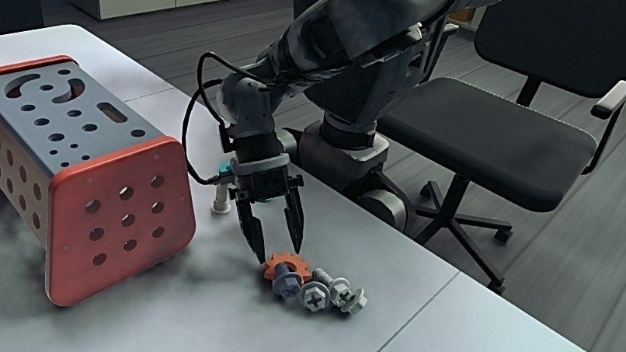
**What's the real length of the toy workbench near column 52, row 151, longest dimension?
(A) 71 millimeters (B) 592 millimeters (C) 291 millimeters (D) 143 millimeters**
C

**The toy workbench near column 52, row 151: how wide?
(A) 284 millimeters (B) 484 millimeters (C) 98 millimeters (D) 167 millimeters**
D

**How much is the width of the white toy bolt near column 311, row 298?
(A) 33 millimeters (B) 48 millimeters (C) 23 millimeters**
A

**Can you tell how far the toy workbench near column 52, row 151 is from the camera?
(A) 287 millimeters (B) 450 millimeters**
B

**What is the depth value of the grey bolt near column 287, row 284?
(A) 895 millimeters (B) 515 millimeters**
B

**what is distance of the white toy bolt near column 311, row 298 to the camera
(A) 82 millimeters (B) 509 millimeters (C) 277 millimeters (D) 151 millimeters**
B

